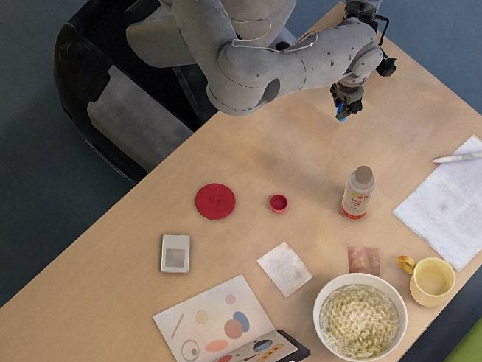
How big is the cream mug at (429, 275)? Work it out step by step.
Actual span ≈ 11.1 cm
Edge pixels: (422, 258), (441, 302)
Span in pixels = √((441 - 422)² + (302 - 258)²) = 48 px
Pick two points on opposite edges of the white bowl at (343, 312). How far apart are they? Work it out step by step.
Actual span ≈ 20.4 cm
Edge pixels: (313, 317), (407, 317)
Span in pixels = 407 - 313 = 94 px
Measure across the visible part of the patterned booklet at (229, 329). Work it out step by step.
Actual span ≈ 22.3 cm
Edge pixels: (175, 359), (265, 311)
Span in pixels = √((265 - 175)² + (359 - 311)²) = 102 px
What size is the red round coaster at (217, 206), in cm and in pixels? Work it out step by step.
Actual span ≈ 9.1 cm
Edge pixels: (195, 201), (235, 201)
Span in pixels = 235 - 195 = 40 px
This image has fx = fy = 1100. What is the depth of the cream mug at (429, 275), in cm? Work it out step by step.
Distance = focal length · actual span / span in pixels = 1100 · 11.1 / 48 = 254.4 cm
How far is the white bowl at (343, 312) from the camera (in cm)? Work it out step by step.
Distance = focal length · actual span / span in pixels = 1100 · 20.4 / 94 = 238.7 cm
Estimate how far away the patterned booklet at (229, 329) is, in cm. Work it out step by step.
Distance = focal length · actual span / span in pixels = 1100 · 22.3 / 102 = 240.5 cm
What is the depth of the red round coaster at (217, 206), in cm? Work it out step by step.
Distance = focal length · actual span / span in pixels = 1100 · 9.1 / 40 = 250.2 cm
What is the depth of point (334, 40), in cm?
214.4
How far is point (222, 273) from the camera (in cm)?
247.7
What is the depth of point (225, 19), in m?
2.060
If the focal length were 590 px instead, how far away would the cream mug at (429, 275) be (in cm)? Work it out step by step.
Distance = focal length · actual span / span in pixels = 590 · 11.1 / 48 = 136.4 cm
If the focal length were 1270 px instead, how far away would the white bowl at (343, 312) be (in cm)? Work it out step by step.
Distance = focal length · actual span / span in pixels = 1270 · 20.4 / 94 = 275.6 cm
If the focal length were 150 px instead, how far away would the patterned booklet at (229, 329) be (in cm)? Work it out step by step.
Distance = focal length · actual span / span in pixels = 150 · 22.3 / 102 = 32.8 cm
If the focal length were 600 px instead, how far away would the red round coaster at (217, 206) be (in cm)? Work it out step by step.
Distance = focal length · actual span / span in pixels = 600 · 9.1 / 40 = 136.5 cm
